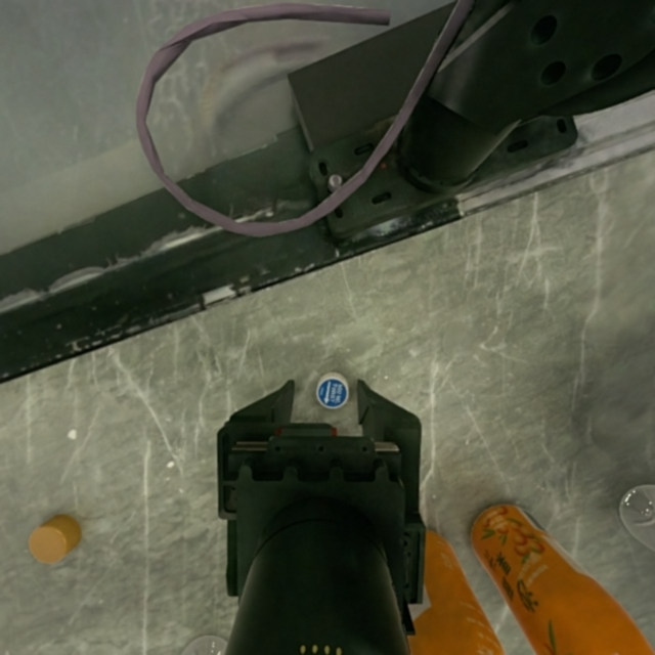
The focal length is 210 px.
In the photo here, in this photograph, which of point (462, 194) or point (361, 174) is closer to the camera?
point (361, 174)

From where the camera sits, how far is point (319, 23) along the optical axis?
0.624ft

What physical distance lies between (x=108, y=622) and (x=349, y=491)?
369 millimetres

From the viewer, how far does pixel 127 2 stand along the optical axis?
0.652 feet

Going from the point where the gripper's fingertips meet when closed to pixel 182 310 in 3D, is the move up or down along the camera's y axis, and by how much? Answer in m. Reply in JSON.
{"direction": "up", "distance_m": 0.078}

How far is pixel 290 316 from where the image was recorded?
0.202 m

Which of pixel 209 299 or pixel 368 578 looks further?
pixel 209 299

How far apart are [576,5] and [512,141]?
13.1cm

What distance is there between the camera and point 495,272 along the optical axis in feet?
0.634

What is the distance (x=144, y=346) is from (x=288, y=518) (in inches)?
8.48

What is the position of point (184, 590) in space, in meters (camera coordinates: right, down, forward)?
(-0.149, 0.274, 0.220)

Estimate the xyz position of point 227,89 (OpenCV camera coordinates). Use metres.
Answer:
(-0.093, -0.221, 0.195)

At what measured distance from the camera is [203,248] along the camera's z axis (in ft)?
0.656

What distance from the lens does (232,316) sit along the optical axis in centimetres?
20.5

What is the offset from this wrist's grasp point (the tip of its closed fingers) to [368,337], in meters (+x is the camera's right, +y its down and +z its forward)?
(0.042, -0.052, 0.007)

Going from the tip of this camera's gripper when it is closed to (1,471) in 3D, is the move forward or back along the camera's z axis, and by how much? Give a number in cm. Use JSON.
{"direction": "forward", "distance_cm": 2.8}

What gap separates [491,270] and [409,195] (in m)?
0.104

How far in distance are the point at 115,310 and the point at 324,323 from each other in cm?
20.6

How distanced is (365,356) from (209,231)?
0.624 feet

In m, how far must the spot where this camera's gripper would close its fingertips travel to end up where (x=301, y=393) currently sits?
0.026

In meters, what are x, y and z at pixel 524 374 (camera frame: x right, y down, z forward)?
(0.184, 0.044, 0.196)

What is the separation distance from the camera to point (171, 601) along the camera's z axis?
221 mm

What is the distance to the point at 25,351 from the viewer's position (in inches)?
8.33

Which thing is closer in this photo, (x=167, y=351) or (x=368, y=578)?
(x=368, y=578)

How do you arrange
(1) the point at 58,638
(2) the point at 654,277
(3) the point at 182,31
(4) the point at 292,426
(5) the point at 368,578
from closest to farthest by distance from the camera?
(5) the point at 368,578 < (4) the point at 292,426 < (3) the point at 182,31 < (2) the point at 654,277 < (1) the point at 58,638

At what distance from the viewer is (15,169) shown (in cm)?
20.6

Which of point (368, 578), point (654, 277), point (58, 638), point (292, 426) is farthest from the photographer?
point (58, 638)
